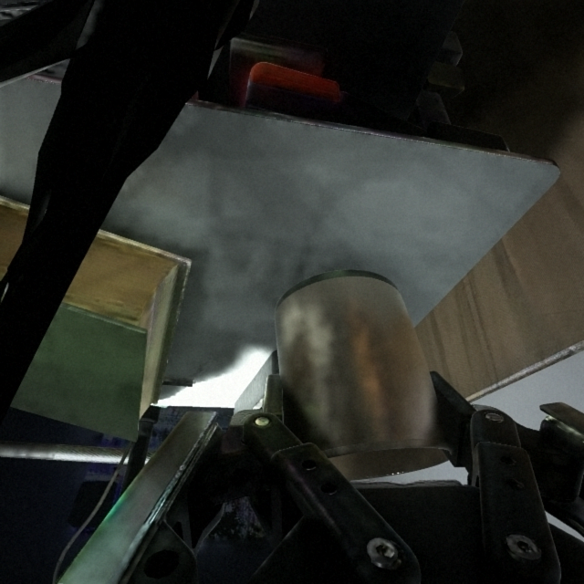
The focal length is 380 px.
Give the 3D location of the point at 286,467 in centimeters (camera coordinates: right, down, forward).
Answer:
(-0.1, 4.2, 9.1)

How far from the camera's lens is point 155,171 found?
0.128 meters

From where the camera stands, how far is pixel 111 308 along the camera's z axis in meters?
0.127

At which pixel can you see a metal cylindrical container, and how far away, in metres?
[355,341], 0.135 metres

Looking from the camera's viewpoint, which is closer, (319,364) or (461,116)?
(319,364)

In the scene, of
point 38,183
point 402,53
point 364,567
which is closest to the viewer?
point 38,183

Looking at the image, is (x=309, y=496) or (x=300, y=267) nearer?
(x=309, y=496)

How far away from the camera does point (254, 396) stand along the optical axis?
0.278 metres

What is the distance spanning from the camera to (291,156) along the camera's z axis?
12.4 cm

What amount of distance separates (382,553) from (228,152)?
0.113 meters

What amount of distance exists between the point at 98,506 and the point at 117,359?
0.389 meters

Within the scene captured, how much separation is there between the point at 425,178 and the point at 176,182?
0.088 metres

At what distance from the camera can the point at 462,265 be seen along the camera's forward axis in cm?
17.8

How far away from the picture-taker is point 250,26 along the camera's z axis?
14.5cm

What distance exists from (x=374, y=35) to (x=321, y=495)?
0.526 feet

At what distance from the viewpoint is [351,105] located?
0.148m

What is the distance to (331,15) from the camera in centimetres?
14.1

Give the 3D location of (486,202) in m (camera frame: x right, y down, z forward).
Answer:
(0.074, -0.034, 0.144)
